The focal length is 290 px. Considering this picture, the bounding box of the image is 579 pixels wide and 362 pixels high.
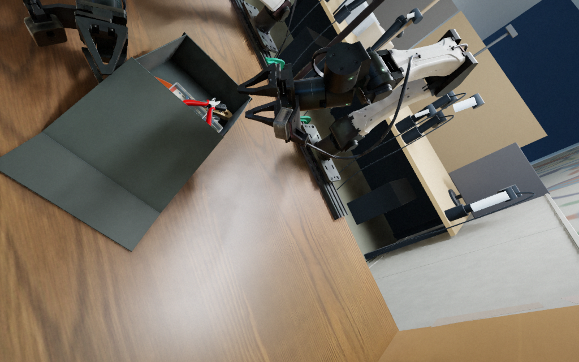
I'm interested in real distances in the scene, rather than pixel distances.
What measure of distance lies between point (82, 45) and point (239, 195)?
40.4 cm

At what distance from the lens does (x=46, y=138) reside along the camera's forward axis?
16.37 inches

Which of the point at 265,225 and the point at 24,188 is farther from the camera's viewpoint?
the point at 265,225

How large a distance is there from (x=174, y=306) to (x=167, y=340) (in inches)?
1.78

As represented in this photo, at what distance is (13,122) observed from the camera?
0.399 meters

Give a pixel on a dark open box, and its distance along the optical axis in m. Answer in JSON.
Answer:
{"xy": [111, 156], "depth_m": 0.456}

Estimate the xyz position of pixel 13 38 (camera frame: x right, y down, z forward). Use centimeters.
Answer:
(-43.3, -22.4, 45.0)

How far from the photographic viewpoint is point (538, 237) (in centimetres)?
114.7

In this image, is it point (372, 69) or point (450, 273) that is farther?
point (450, 273)

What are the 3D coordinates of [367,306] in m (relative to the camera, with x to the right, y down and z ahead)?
(0.210, 0.335, 0.769)

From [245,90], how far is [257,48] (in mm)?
544

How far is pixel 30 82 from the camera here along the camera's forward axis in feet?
1.436

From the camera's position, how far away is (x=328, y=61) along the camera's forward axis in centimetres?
44.5

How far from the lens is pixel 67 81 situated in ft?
1.572

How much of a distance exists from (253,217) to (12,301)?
39.0 cm

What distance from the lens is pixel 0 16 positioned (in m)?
0.452

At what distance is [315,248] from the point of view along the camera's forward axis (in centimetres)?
72.8

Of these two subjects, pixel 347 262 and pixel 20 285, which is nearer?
pixel 20 285
